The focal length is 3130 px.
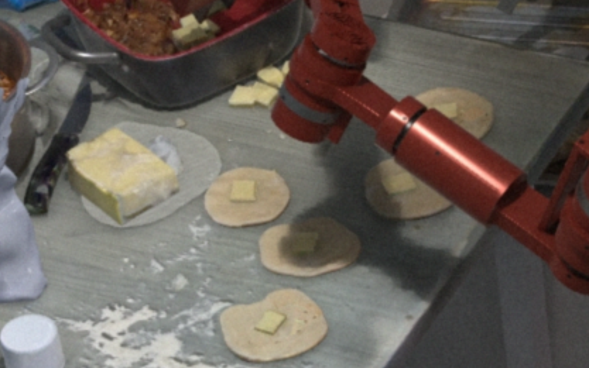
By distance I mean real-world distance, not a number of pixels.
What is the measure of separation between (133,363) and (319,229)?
26.5cm

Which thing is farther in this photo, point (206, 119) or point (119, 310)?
point (206, 119)

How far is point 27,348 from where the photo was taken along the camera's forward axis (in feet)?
10.336

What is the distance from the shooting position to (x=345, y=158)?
11.203ft

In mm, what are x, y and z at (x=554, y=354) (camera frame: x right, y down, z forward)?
(324, 213, 3908)

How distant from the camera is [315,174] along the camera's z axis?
3.399 meters

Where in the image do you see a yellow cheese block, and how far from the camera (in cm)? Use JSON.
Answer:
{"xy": [153, 167], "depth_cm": 338.4}

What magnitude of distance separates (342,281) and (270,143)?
0.262 m

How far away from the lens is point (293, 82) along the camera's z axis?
120.80 inches

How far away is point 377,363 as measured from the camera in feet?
10.308

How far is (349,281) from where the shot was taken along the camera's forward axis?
10.658ft

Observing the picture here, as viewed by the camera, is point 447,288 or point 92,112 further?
point 92,112

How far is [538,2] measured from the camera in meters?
4.037

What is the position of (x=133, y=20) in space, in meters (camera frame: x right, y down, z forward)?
(-0.186, -0.189, 3.620)

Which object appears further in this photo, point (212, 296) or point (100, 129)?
point (100, 129)

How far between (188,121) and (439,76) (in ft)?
0.939

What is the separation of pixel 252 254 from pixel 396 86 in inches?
12.49

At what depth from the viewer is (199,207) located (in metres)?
3.378
